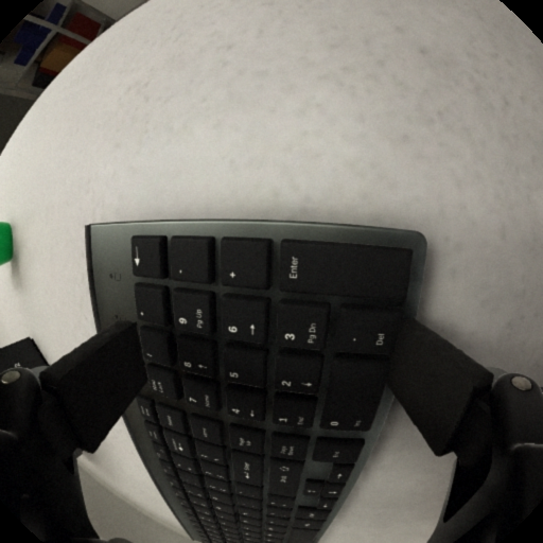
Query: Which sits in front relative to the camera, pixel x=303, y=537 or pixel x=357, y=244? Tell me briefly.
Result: Pixel x=357, y=244 is the nearer one.
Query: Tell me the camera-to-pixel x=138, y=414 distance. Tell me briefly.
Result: Roughly 10.8 cm.
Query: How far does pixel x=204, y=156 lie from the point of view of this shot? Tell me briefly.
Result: Approximately 8.9 cm.
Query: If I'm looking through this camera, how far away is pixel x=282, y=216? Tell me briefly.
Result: Roughly 8.4 cm from the viewpoint.
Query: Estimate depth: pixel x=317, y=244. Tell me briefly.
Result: Roughly 6.8 cm from the viewpoint.
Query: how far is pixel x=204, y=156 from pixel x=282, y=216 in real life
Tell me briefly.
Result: About 4.2 cm.
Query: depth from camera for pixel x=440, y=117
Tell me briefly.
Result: About 6.0 cm from the camera.
